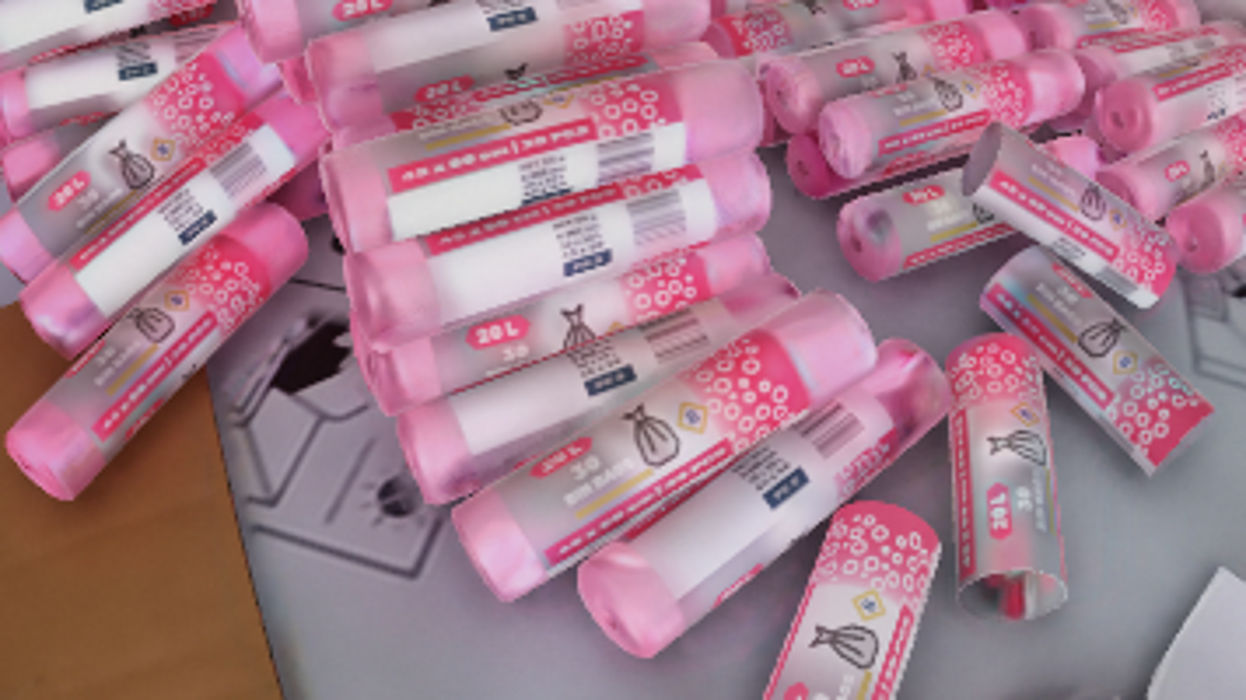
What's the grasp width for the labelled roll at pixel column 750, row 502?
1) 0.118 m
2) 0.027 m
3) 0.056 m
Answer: 2
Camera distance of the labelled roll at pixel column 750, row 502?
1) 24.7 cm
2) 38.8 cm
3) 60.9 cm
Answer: 1
